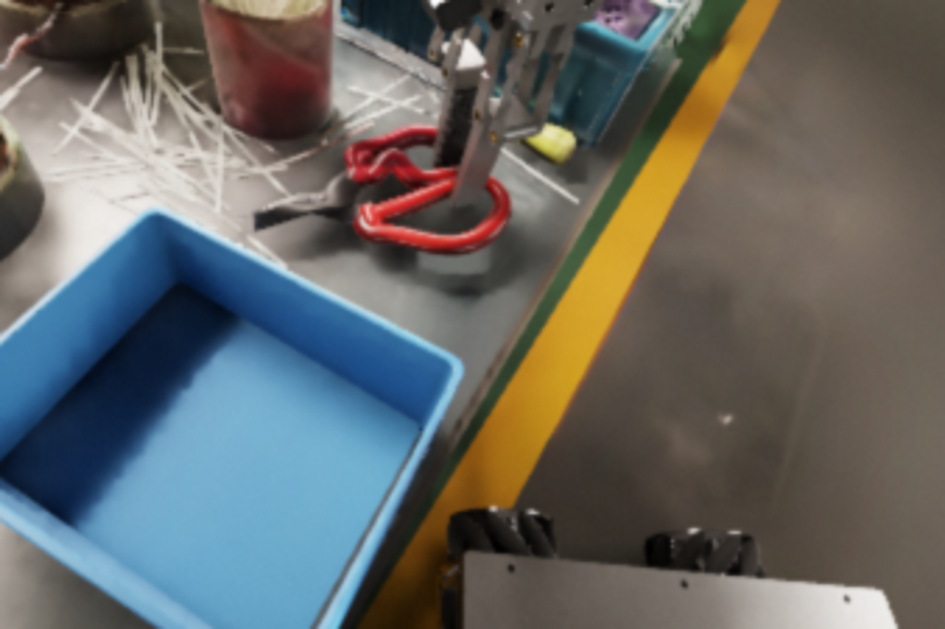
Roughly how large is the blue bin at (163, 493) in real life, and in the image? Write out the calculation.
Real size ≈ 18.3 cm
Opposite edges: (33, 307), (380, 542)
Size in pixels = √((380 - 33)² + (542 - 307)²) = 419 px
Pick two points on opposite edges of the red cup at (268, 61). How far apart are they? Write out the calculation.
Real size ≈ 8.0 cm
Opposite edges: (212, 64), (332, 59)
Size in pixels = √((332 - 212)² + (64 - 59)²) = 120 px
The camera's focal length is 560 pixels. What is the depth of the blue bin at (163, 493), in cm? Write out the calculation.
Depth = focal length · real size / size in pixels = 560 · 18.3 / 419 = 24.5 cm
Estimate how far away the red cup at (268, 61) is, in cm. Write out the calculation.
Depth = focal length · real size / size in pixels = 560 · 8.0 / 120 = 37.3 cm
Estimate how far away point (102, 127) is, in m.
0.392
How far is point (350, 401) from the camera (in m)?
0.310
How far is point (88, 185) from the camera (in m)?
0.367
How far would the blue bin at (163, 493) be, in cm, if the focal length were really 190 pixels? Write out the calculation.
Depth = focal length · real size / size in pixels = 190 · 18.3 / 419 = 8.3 cm
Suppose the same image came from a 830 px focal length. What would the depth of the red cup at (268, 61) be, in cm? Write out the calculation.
Depth = focal length · real size / size in pixels = 830 · 8.0 / 120 = 55.3 cm
